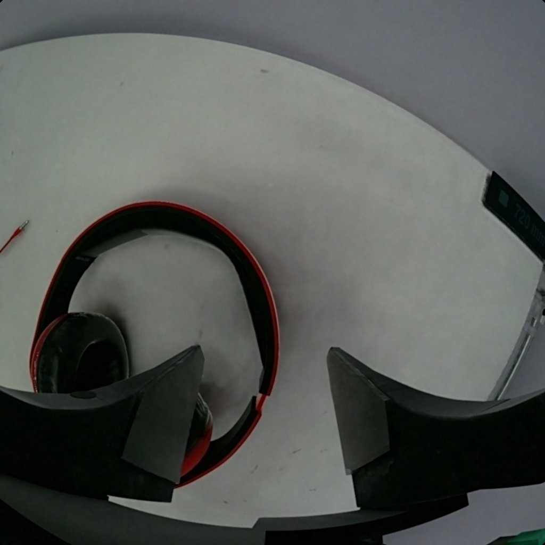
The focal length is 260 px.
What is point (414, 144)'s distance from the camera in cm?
17.0

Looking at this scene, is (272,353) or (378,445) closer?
(378,445)

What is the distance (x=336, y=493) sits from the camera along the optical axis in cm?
19.4

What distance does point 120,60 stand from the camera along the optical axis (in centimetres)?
17.3

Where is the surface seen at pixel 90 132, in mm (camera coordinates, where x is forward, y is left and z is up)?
(179, 168, 129)

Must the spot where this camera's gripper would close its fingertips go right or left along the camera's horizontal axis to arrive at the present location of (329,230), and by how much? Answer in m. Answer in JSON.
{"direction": "right", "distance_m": 0.044}

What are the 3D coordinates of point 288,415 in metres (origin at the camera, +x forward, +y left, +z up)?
(0.189, -0.012, -0.114)

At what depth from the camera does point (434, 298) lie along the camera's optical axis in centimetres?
17.8

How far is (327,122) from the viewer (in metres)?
0.172

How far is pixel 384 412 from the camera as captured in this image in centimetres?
6.1

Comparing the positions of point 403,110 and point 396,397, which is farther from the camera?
point 403,110

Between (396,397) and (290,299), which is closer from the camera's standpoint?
(396,397)

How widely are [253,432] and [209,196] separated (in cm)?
19.0

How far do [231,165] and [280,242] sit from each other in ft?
0.215

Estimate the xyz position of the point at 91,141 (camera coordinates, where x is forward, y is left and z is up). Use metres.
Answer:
(0.180, 0.165, 0.119)

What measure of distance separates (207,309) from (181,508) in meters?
0.250

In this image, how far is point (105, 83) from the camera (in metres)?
0.175

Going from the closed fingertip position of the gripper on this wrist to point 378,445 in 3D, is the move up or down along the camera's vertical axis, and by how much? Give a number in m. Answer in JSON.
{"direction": "down", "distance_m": 0.016}

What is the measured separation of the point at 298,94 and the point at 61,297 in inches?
9.30

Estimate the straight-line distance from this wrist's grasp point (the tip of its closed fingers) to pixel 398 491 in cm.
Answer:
8.8

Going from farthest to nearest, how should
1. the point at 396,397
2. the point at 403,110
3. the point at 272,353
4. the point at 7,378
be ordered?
the point at 7,378 → the point at 403,110 → the point at 272,353 → the point at 396,397

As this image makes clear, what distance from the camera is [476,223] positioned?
172mm

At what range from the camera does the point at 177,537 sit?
0.076 feet

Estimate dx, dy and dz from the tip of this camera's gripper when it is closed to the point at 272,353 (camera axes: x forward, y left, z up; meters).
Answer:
(0.018, -0.004, -0.010)

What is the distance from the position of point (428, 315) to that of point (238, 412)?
0.169 m

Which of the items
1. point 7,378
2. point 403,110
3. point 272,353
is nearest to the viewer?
point 272,353

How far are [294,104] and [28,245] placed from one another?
0.287 meters
